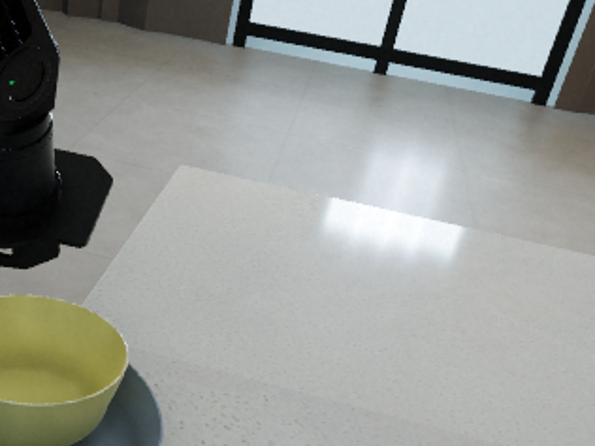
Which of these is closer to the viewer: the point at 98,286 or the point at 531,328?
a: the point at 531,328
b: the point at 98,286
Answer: b
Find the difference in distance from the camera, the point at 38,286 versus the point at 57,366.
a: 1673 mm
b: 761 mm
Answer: a
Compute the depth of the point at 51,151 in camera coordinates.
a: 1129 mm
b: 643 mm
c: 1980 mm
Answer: b
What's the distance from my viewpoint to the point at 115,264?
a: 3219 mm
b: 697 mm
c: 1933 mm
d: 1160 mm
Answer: b
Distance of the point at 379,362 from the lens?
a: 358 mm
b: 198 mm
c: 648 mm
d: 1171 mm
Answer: c
